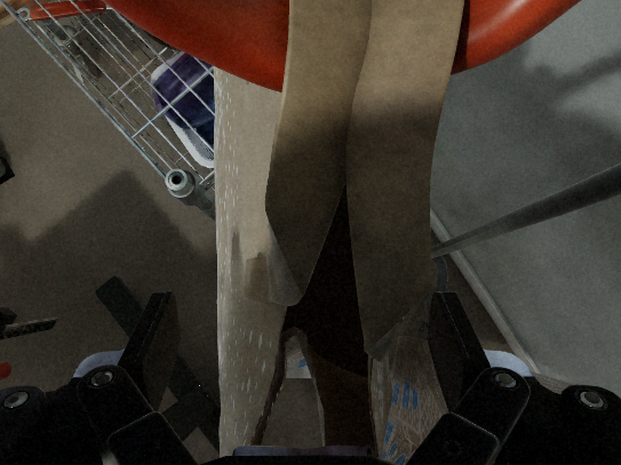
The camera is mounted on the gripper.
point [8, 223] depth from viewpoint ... 1.55 meters
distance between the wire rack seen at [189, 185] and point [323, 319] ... 0.21 meters
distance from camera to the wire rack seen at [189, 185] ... 0.53 meters
